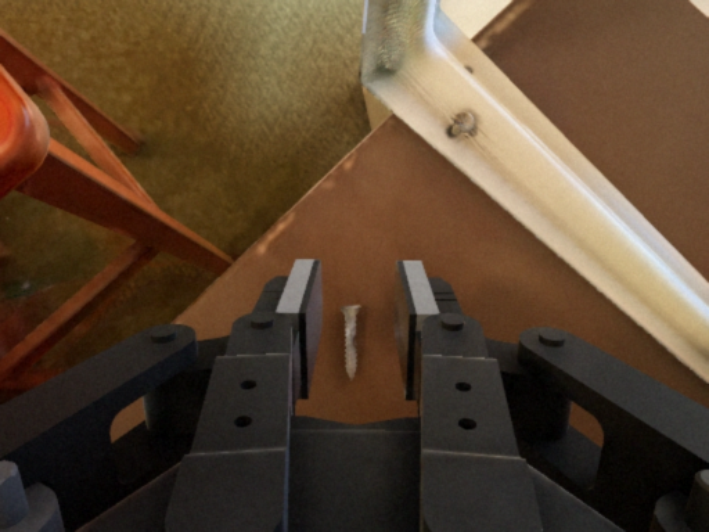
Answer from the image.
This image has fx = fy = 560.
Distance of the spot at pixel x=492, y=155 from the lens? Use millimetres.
193mm
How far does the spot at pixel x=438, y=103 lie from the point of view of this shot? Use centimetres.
19.4cm
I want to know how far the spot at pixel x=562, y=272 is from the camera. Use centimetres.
19.3cm
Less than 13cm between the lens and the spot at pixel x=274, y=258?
no
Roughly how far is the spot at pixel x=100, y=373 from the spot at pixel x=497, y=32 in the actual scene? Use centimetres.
17.8cm
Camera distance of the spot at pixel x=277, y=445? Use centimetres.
7.1cm
